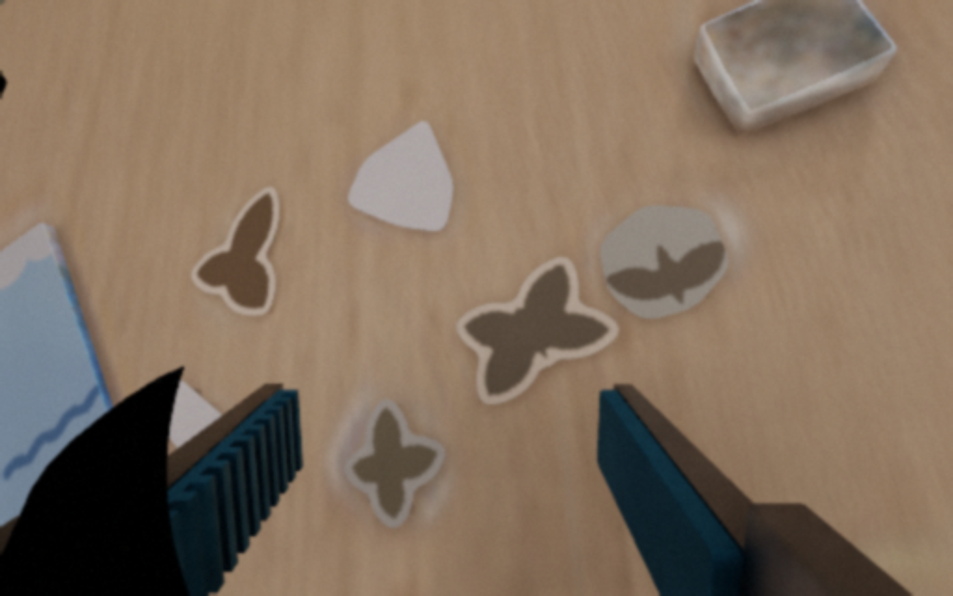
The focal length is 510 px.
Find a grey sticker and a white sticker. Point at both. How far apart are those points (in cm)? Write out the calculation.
Grey sticker: pixel (671, 259), depth ≈ 22.6 cm
White sticker: pixel (414, 187), depth ≈ 27.0 cm
Difference across the image ≈ 12.7 cm
Depth difference = 27.0 - 22.6 = 4.4 cm
Straight-line distance = sqrt(difference across the image^2 + depth difference^2) = sqrt(12.7^2 + 4.4^2) = 13.4 cm
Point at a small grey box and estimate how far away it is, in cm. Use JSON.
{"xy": [754, 92], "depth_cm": 22.3}
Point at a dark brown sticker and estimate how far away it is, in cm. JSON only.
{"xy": [222, 269], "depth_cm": 28.6}
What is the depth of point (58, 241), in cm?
32.7
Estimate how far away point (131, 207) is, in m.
0.321
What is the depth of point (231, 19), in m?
0.349
